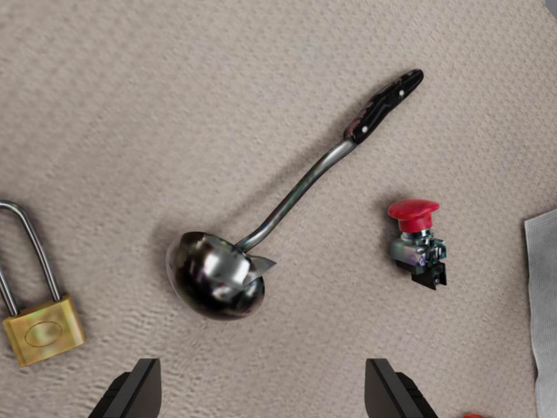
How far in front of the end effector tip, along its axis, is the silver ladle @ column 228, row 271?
8.6cm.
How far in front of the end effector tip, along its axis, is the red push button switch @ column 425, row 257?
15.7cm.
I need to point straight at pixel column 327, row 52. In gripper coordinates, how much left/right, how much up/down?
Right by 5.0cm; up by 16.8cm.
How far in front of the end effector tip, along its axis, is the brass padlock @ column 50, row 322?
7.9cm.
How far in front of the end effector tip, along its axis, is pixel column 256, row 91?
14.5cm.
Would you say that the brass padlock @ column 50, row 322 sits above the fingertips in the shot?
Yes.
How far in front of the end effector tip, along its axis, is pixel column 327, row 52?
16.6cm.
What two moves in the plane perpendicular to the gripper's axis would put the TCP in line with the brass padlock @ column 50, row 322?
Left by 13.0cm; down by 1.2cm.
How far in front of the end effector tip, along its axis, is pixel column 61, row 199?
9.9cm.
